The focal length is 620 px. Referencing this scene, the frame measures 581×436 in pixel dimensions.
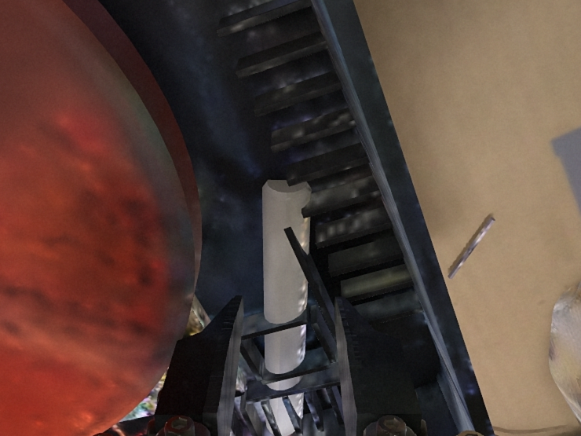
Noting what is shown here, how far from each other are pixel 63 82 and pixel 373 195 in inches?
3.09

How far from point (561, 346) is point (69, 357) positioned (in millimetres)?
222

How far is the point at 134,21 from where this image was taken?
0.461 feet

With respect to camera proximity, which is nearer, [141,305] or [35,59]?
[35,59]

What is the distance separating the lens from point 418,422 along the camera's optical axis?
0.388 ft

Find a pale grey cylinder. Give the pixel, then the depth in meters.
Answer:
(277,211), 0.160 meters

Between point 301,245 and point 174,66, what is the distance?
0.186 feet

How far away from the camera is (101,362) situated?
0.481 ft

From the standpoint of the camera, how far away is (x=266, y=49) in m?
0.143

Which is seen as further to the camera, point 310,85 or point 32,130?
point 310,85

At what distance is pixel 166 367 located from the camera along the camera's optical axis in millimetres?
149

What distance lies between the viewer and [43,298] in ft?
0.446

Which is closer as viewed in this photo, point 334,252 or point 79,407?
point 79,407

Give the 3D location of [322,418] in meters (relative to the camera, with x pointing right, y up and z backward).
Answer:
(0.011, -0.068, -0.209)

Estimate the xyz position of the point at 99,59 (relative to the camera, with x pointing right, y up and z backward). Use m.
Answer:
(-0.033, 0.027, -0.107)

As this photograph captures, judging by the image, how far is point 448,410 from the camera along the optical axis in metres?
0.193

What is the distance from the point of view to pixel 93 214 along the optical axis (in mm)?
124

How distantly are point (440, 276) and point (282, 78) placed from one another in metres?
0.059
